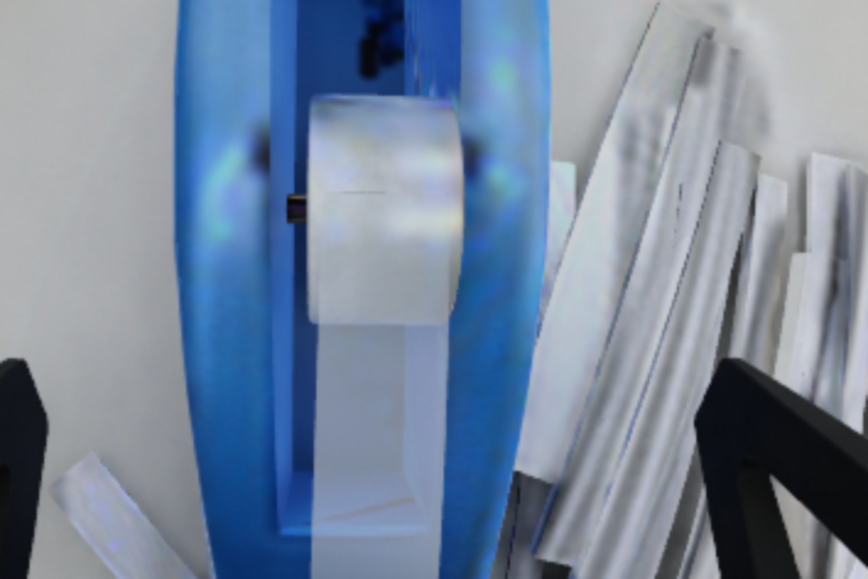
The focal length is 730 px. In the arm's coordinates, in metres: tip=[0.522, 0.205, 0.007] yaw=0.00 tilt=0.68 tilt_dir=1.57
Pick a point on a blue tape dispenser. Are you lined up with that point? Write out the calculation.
Blue tape dispenser: at (364, 42)
Spot straight below the gripper: (357, 352)
Error right in the image: about 0.002 m
Error up in the image: about 0.081 m
Image right, in the arm's axes = (cos(yaw), sin(yaw)) = (cos(0.00), sin(0.00)) = (1.000, 0.000)
Image up, in the arm's axes = (-sin(yaw), cos(yaw)) = (0.000, 1.000)
Move = error right * image right + error up * image up = 0.002 * (1.000, 0.000) + 0.081 * (0.000, 1.000) = (0.002, 0.081) m
Target = tip + move = (0.522, 0.205) + (0.002, 0.081) = (0.524, 0.286) m
Length of the move = sqrt(0.002^2 + 0.081^2) = 0.081 m
Lined up (within 0.02 m)? 0.081 >= 0.02, so no
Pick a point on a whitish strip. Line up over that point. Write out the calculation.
Whitish strip: at (123, 540)
Spot straight below the gripper: (357, 352)
Error right in the image: about -0.065 m
Error up in the image: about -0.055 m
Image right, in the arm's axes = (cos(yaw), sin(yaw)) = (cos(0.00), sin(0.00)) = (1.000, 0.000)
Image up, in the arm's axes = (-sin(yaw), cos(yaw)) = (0.000, 1.000)
Move = error right * image right + error up * image up = -0.065 * (1.000, 0.000) + (-0.055) * (0.000, 1.000) = (-0.065, -0.055) m
Target = tip + move = (0.522, 0.205) + (-0.065, -0.055) = (0.457, 0.150) m
Length of the move = sqrt((-0.065)^2 + (-0.055)^2) = 0.085 m
Lined up to begin with (within 0.02 m)? 0.085 >= 0.02, so no
